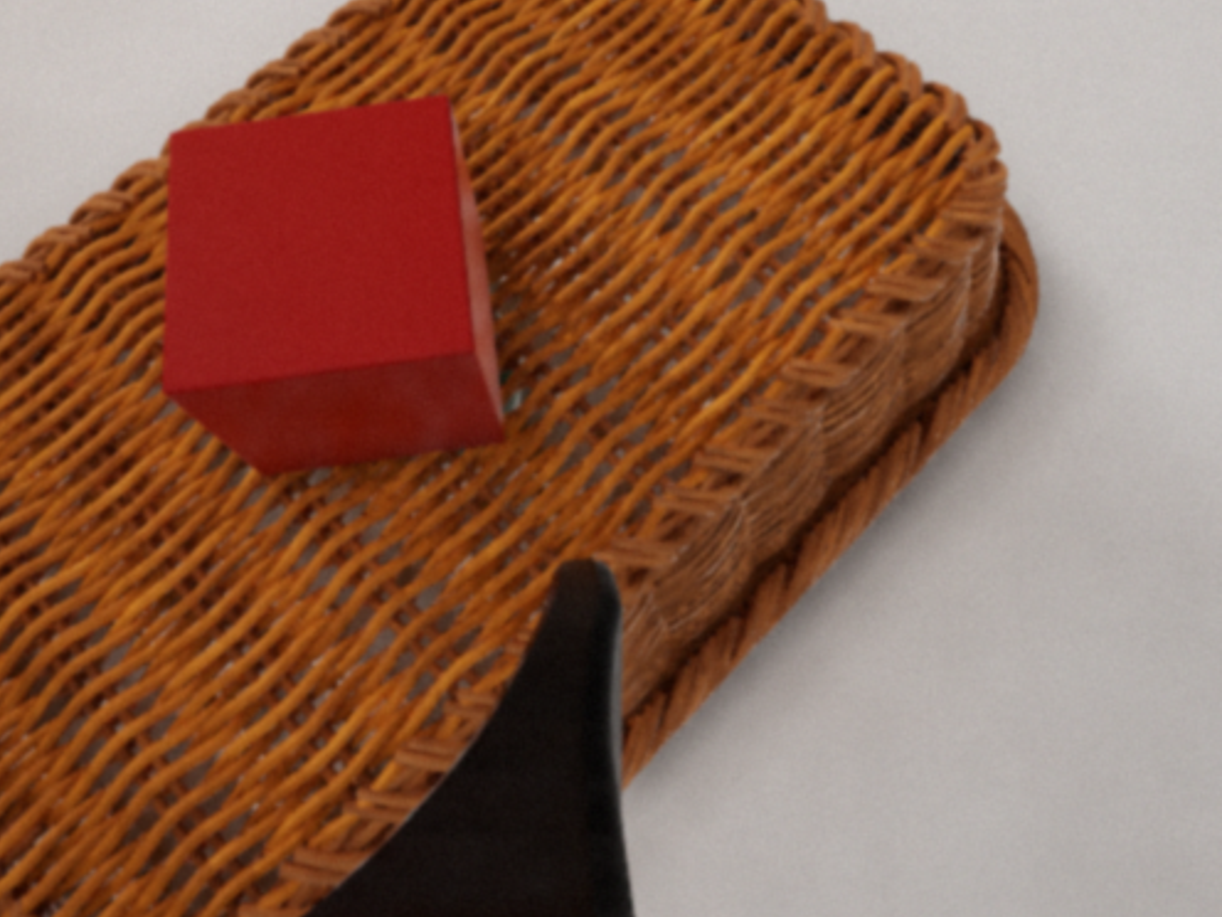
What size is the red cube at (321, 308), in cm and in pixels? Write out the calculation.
Physical size ≈ 6.4 cm
Edge pixels: (295, 113), (343, 465)
Size in the image = √((343 - 295)² + (465 - 113)²) = 355 px
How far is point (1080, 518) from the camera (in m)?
0.247
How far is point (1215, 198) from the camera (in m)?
0.279
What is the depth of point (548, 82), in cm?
22.8
